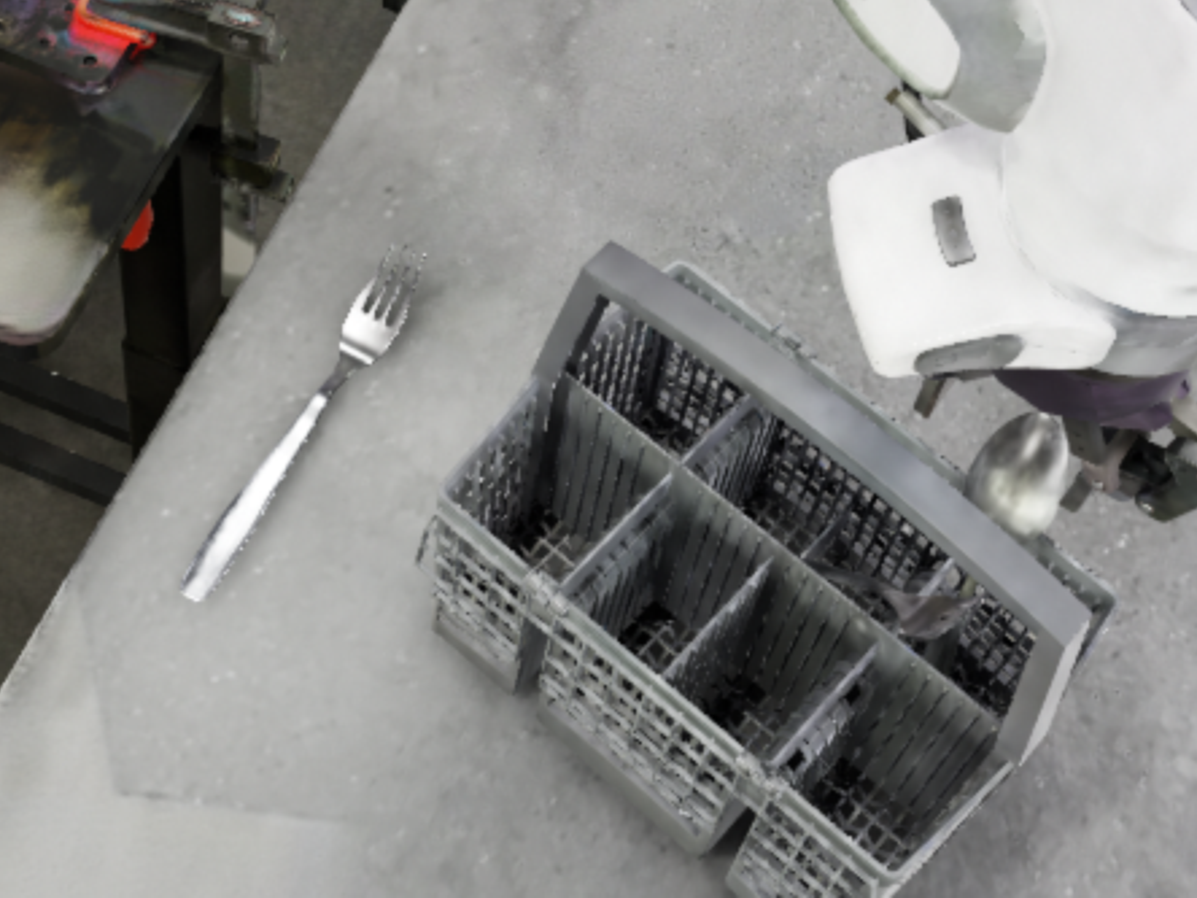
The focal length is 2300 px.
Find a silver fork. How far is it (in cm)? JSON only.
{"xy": [362, 333], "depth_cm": 102.4}
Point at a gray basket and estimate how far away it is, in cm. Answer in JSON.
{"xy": [713, 578], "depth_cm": 90.8}
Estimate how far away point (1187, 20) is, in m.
0.530
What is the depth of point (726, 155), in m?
1.099
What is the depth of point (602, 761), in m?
0.912
